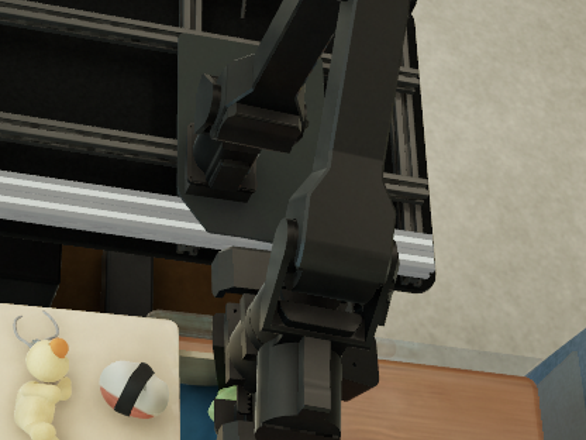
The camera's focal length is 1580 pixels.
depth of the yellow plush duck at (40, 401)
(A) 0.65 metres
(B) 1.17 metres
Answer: (B) 1.17 metres
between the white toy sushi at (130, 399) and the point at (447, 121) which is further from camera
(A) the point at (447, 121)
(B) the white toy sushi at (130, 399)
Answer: (A) the point at (447, 121)
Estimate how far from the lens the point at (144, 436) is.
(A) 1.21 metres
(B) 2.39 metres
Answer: (A) 1.21 metres
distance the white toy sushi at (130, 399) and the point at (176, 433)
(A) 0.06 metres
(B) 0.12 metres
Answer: (A) 0.06 metres
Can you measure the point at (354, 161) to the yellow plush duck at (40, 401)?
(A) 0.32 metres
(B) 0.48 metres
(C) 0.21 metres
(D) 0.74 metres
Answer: (A) 0.32 metres
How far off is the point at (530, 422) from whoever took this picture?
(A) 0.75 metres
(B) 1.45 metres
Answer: (B) 1.45 metres
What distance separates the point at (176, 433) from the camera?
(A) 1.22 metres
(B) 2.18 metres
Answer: (A) 1.22 metres
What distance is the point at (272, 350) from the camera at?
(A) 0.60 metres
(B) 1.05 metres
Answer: (B) 1.05 metres
